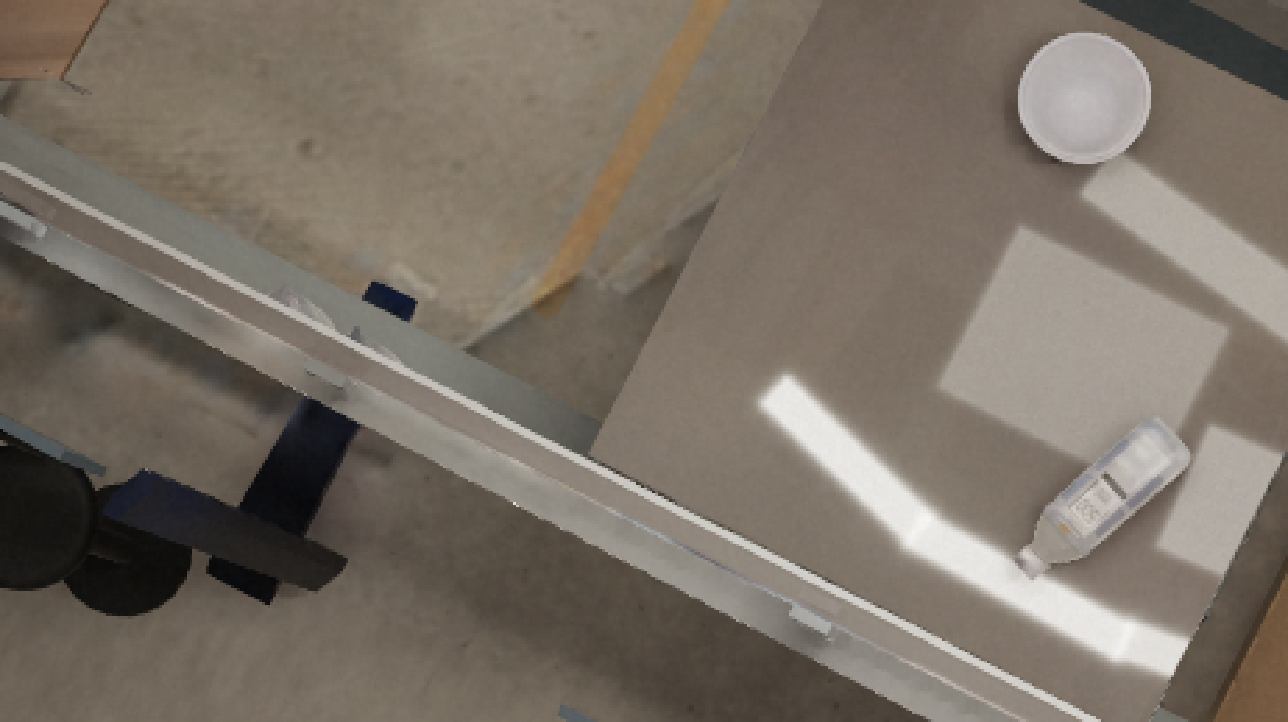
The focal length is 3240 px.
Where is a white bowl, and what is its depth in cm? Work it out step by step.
Position in the image: (1080, 96)
Edge pixels: (1038, 144), (1131, 51)
Apparent size = √((1131 − 1038)² + (144 − 51)²) = 132 px
Actual size ≈ 13.1 cm
Depth = focal length × actual size ÷ apparent size = 3240 × 13.1 ÷ 132 = 321.5 cm
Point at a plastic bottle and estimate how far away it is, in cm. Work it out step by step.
Position in the image: (1066, 531)
Edge pixels: (1020, 570), (1175, 434)
Apparent size = √((1175 − 1020)² + (570 − 434)²) = 206 px
Actual size ≈ 20.1 cm
Depth = focal length × actual size ÷ apparent size = 3240 × 20.1 ÷ 206 = 316.1 cm
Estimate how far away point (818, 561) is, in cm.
323.0
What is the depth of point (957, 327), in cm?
324.9
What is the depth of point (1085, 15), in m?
3.278
